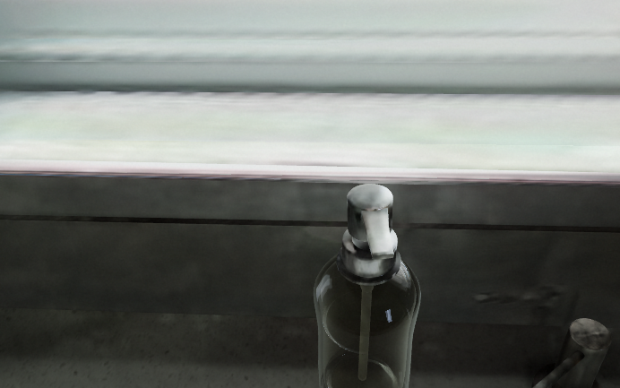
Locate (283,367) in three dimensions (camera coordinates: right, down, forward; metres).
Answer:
(-0.021, 0.138, 0.456)

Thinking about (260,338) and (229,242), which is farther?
(260,338)

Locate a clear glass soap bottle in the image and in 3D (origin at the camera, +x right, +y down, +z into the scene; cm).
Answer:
(373, 372), at (4.1, 11.6, 37.1)

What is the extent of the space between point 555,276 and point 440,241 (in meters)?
0.10

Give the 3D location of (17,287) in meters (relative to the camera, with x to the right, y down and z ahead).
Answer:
(-0.253, 0.081, 0.498)

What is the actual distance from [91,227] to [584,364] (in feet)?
1.21

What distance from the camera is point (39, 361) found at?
470 millimetres

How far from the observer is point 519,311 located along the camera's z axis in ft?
1.54

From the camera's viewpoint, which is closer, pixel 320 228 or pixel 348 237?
pixel 348 237

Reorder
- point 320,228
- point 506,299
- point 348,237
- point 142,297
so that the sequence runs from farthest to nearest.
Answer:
point 142,297
point 506,299
point 320,228
point 348,237

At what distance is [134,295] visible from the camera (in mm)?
493

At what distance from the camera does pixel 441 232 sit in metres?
0.42

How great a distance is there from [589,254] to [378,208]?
0.690 feet

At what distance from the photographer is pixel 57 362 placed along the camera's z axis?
46.9 cm

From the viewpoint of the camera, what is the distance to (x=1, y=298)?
0.51 metres

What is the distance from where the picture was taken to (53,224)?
1.469 feet

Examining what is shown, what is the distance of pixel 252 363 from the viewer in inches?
18.14

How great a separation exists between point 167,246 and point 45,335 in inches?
5.63
